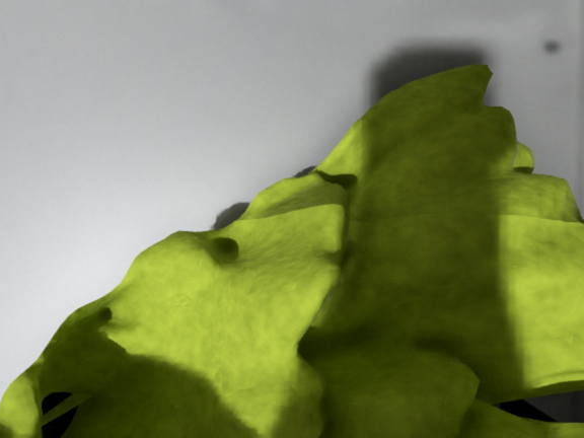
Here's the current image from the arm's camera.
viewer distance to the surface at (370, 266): 8.3 centimeters
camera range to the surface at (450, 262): 7.8 centimeters
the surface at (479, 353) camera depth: 8.0 centimeters
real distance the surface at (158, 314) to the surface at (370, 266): 4.3 centimeters
